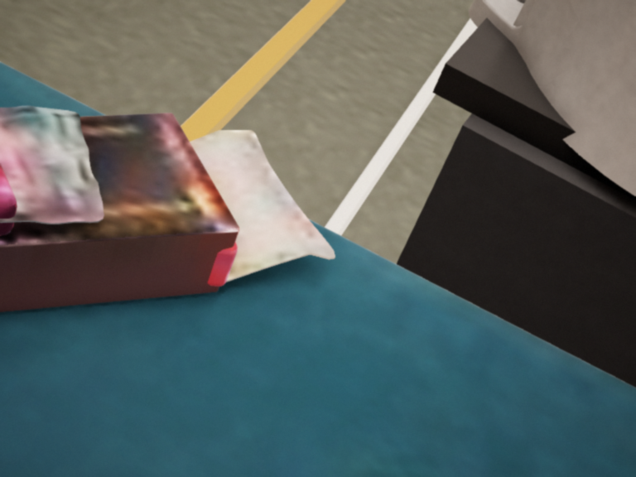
- How far apart, point to point, are the surface at <546, 195> and the surface at <259, 201>?
1. 12 cm
2. 7 cm
3. 3 cm
4. 4 cm
- 1
- What depth does the camera see the surface at <600, 226> at?
1. 20 cm
2. 37 cm
- 2
- How much distance lies between the surface at <600, 226> and the surface at <98, 146>, point to point?
1. 5 cm
2. 9 cm
3. 18 cm
- 3
- Give the depth of the surface at <34, 118> relative to the camera.
1. 14 cm
2. 26 cm
- 2
- Depth of the surface at <259, 201> from the viewer?
1. 193 cm
2. 29 cm
3. 103 cm
4. 55 cm
- 2
- camera distance: the surface at <98, 146> less than the surface at <546, 195>?
1. Yes
2. No
- 1
- Is it more than 80 cm from the camera to the surface at <591, 228>?
1. Yes
2. No
- 2
